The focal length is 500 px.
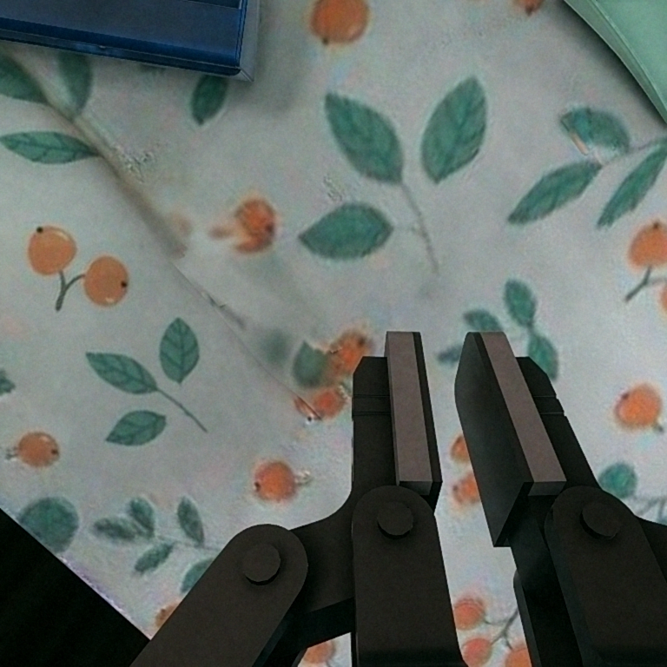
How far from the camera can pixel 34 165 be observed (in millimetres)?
234

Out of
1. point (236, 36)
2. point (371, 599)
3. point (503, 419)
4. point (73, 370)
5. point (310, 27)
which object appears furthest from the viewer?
point (73, 370)

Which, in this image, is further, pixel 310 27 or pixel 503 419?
pixel 310 27

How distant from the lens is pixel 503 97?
22.9 centimetres

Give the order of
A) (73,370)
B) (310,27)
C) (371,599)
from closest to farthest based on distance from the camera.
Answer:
1. (371,599)
2. (310,27)
3. (73,370)

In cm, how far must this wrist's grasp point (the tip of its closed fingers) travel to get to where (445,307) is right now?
14.9

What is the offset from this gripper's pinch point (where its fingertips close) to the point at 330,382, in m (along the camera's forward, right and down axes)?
(0.151, -0.024, 0.014)

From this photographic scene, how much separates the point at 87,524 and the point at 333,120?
246 mm

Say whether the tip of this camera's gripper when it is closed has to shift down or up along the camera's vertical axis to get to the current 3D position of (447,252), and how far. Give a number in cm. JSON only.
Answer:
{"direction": "up", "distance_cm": 5.0}

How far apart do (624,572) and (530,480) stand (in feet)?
0.054

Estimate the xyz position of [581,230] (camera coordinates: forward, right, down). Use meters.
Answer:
(0.242, 0.119, -0.049)

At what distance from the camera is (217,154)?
0.233 metres

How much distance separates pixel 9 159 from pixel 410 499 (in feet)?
0.817

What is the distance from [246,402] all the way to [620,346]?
0.192 metres

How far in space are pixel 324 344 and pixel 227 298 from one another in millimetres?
53

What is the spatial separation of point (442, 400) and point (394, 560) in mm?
199

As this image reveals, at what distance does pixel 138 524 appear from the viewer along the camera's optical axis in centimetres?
27.5

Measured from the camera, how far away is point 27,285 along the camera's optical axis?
246 millimetres

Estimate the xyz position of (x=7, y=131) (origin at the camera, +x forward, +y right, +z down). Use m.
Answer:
(0.230, -0.149, -0.092)

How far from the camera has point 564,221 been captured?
0.241 m

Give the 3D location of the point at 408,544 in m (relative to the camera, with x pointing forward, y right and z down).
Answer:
(0.069, 0.010, 0.029)

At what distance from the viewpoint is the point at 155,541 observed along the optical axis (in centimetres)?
27.7

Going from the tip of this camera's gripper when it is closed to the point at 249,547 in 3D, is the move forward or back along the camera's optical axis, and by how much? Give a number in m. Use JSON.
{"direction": "back", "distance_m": 0.038}

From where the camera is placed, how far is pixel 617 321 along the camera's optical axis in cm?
25.2

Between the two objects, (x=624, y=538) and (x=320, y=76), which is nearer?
(x=624, y=538)

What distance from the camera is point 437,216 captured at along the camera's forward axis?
0.788 ft

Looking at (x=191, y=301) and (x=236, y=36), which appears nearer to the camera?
(x=236, y=36)
